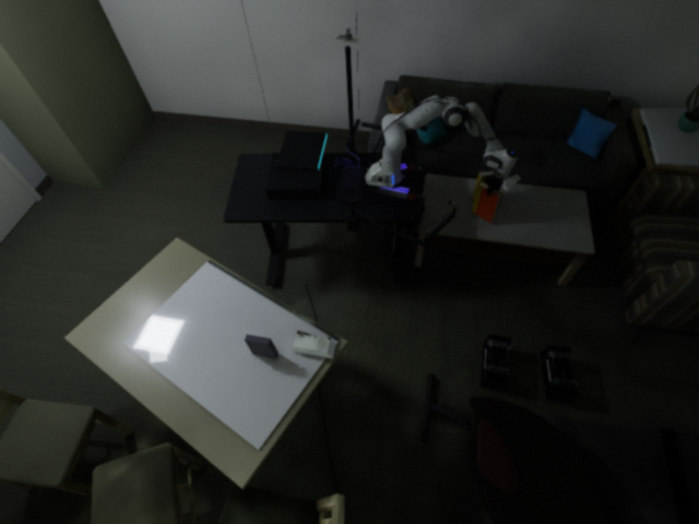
Q: Distance from camera to the white box seen at (326,348): does it exceed 2.9m?
A: no
Q: Distance from camera to the white rectangular sheet seen at (196,348): does it exceed 0.8m?
A: yes
Q: Distance from camera to the dark grey box seen at (264,343): does it exceed 0.88m?
A: yes
